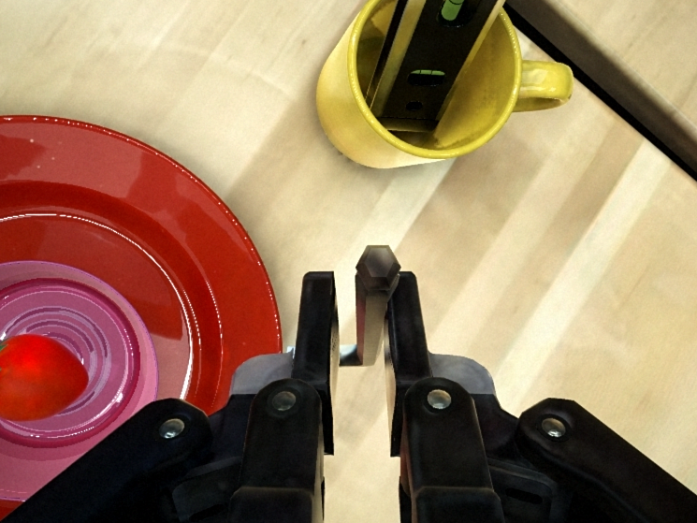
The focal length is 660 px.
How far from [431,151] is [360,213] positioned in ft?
0.343

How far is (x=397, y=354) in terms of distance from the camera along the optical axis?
125 millimetres

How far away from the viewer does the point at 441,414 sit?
0.109m

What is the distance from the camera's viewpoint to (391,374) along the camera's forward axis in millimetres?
126

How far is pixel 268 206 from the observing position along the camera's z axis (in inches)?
15.55

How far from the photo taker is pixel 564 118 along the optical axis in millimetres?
435

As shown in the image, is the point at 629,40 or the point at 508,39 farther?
the point at 629,40

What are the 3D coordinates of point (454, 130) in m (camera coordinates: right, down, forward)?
(0.059, -0.074, 0.369)

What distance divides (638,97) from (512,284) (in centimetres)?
16.3

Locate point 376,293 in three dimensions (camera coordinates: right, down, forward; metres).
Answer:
(0.006, 0.006, 0.133)

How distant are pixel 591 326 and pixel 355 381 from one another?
16.9 cm

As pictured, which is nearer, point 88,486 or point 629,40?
point 88,486

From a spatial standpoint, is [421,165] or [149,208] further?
[421,165]

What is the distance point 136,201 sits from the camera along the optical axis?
36.2 cm

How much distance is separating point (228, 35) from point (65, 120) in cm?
10.5

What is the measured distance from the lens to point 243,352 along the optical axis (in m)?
0.378

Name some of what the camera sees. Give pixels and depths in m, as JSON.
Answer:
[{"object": "small red toy", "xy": [17, 376], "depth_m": 0.319}]

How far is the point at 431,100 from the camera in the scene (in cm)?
35.8
